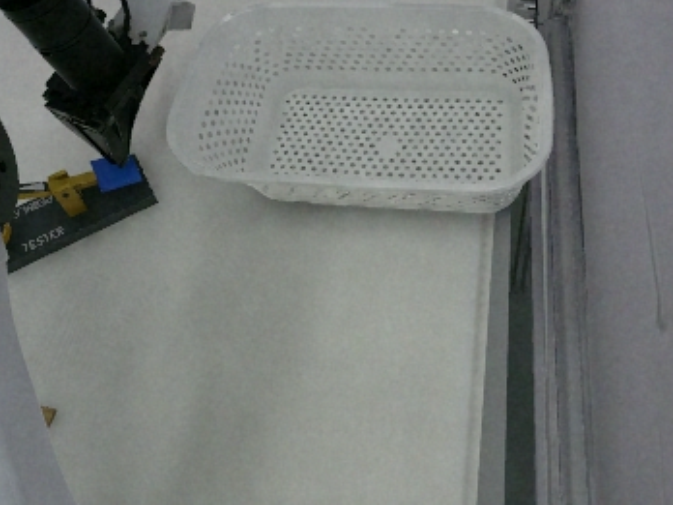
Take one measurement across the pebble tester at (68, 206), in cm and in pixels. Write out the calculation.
Real size: about 6.9 cm
Edges: (53, 174), (83, 237)
Size in the image = sqrt((83 - 53)^2 + (237 - 174)^2) = 70 px
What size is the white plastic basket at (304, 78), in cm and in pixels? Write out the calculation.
Real size: about 35.1 cm
Edges: (174, 100), (553, 110)
Size in the image = sqrt((553 - 174)^2 + (110 - 100)^2) = 379 px
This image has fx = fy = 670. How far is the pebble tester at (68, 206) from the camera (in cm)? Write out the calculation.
Distance from the camera = focal length * real size / size in the image = 670 * 6.9 / 70 = 66.0 cm
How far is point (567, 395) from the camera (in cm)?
57.7
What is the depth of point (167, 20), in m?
0.618
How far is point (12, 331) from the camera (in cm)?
33.9
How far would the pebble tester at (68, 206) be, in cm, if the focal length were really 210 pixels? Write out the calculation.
Distance from the camera = focal length * real size / size in the image = 210 * 6.9 / 70 = 20.7 cm
